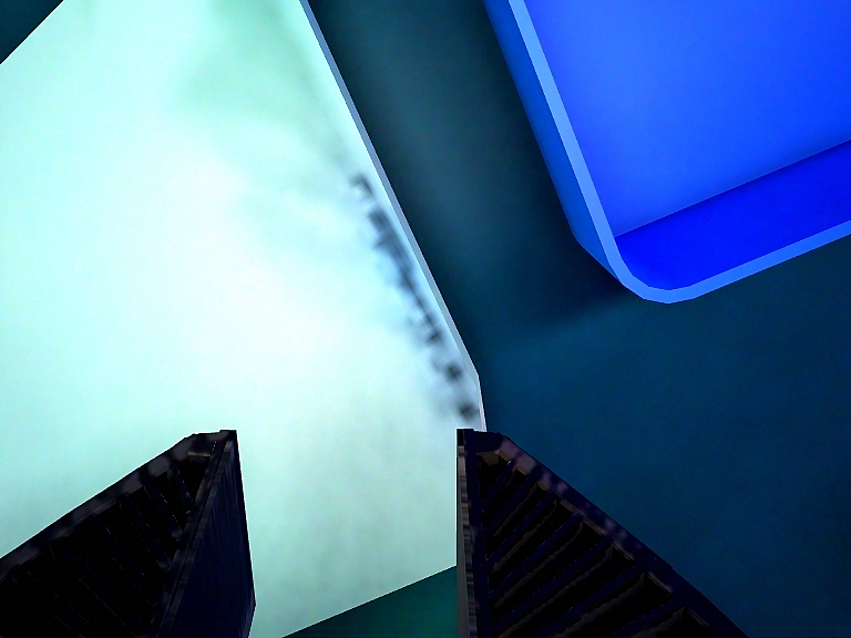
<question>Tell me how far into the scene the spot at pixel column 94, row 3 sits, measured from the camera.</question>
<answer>17.7 cm</answer>
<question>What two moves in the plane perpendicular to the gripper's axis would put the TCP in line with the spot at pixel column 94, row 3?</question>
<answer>left by 6.0 cm / up by 3.8 cm</answer>
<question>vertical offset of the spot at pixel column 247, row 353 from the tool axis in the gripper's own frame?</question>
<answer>down by 3.1 cm</answer>
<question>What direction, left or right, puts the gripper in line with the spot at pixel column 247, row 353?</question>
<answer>left</answer>
